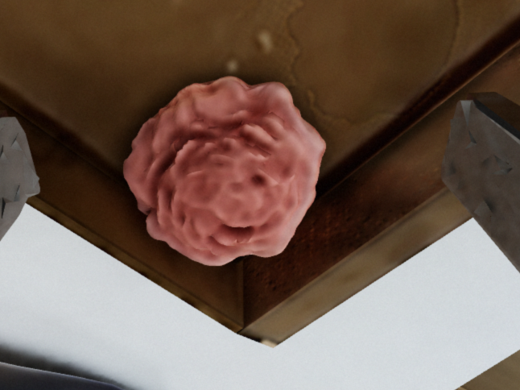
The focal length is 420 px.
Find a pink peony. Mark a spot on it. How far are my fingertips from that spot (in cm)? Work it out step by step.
Where the fingertips would meet: pixel (236, 147), depth ≈ 7.3 cm
Pink peony: pixel (257, 172), depth ≈ 10.6 cm
Ahead = object depth - fingertip depth = 10.6 - 7.3 = 3.3 cm
Right of the fingertips ≈ 0.5 cm
Down from the fingertips ≈ 0.4 cm
Straight-line distance = sqrt(ahead^2 + right^2 + down^2) = sqrt(3.3^2 + 0.5^2 + 0.4^2) = 3.4 cm
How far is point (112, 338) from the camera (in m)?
0.22
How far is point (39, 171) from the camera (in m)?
0.11
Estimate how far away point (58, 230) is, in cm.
18.5
